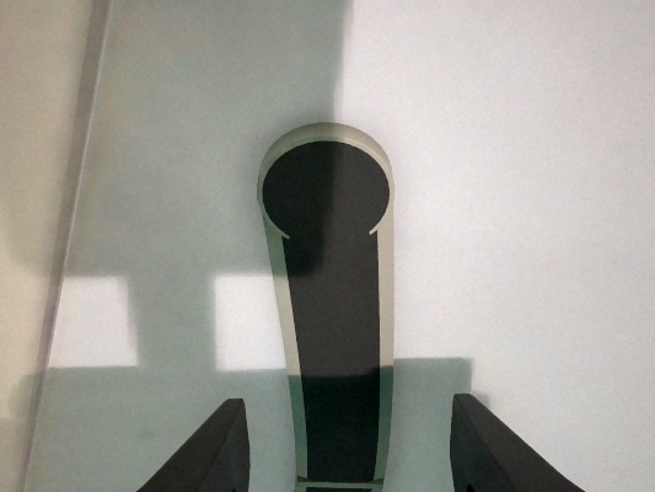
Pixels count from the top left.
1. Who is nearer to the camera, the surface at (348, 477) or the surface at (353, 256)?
the surface at (353, 256)
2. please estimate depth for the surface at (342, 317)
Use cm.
approx. 10.8 cm
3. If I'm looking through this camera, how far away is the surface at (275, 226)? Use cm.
approx. 9.6 cm
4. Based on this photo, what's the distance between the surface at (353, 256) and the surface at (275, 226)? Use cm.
approx. 1.3 cm
